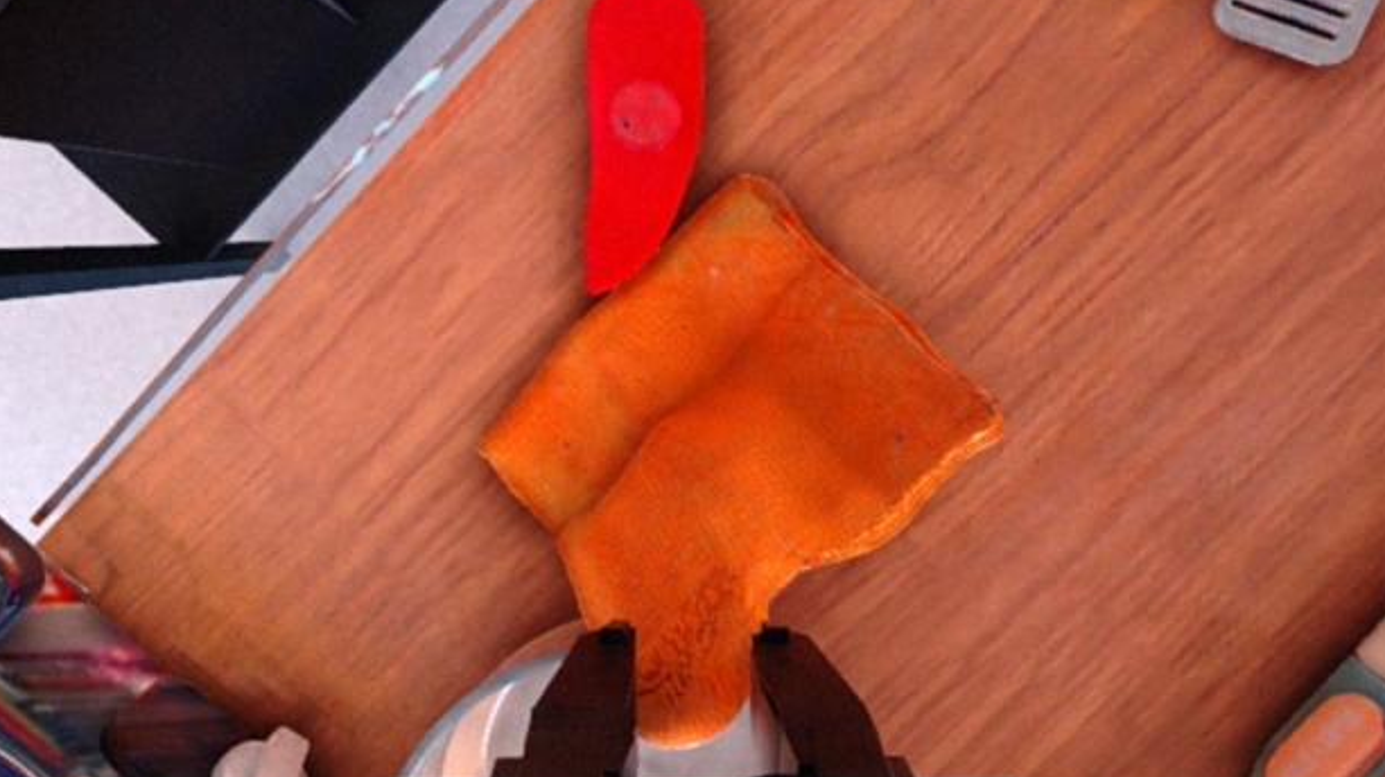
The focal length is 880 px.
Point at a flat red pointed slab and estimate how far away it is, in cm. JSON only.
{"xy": [658, 143], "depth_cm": 22.4}
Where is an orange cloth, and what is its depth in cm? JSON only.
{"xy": [760, 450], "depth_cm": 20.9}
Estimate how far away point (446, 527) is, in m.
0.249
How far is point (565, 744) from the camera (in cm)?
13.1
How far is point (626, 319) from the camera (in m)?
0.231
